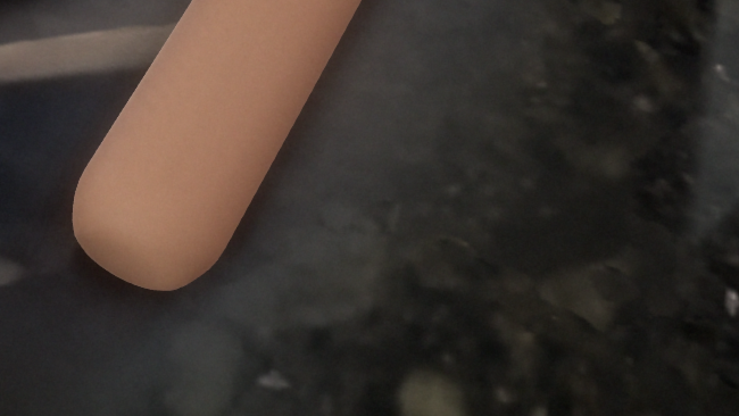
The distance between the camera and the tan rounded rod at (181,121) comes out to three hundred ten millimetres.
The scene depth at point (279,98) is three hundred twenty-six millimetres.
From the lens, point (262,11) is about three hundred twenty-eight millimetres away.
